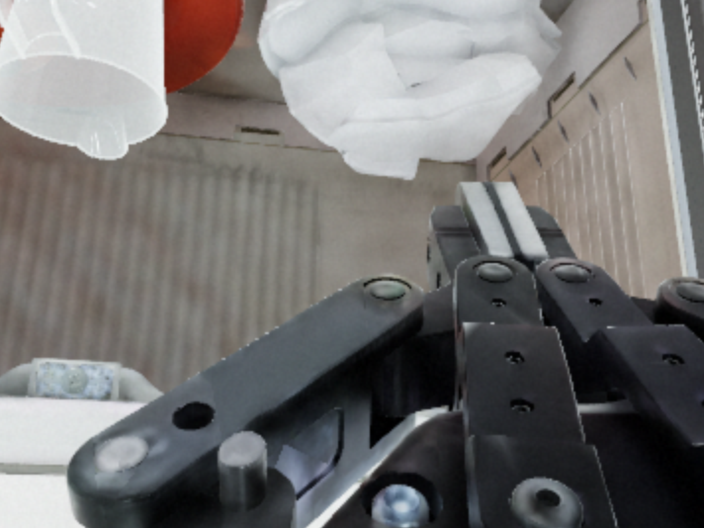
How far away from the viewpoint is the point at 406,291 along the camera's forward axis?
120mm

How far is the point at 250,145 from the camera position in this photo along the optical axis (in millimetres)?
543

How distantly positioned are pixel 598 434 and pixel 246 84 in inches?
18.50

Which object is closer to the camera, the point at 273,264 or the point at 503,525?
the point at 503,525

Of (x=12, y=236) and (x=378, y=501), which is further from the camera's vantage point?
(x=12, y=236)

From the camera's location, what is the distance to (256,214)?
535 mm

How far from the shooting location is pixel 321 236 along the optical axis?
1.777 ft

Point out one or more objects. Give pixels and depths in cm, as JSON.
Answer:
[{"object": "white towel", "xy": [372, 91], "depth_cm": 37.5}, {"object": "clear plastic measuring cup", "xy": [76, 22], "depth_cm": 33.9}]

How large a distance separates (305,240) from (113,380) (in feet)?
1.079

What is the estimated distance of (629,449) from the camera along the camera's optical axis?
0.304 feet

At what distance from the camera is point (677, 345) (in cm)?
10.1

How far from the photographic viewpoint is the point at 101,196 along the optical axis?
517mm

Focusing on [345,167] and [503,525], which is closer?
[503,525]

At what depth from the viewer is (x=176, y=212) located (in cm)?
52.5

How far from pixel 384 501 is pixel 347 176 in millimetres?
480

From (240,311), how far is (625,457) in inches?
17.20

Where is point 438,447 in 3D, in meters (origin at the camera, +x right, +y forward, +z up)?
(0.010, 0.091, -0.021)

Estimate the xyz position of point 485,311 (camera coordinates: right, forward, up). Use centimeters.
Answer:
(1.9, 11.5, -0.7)
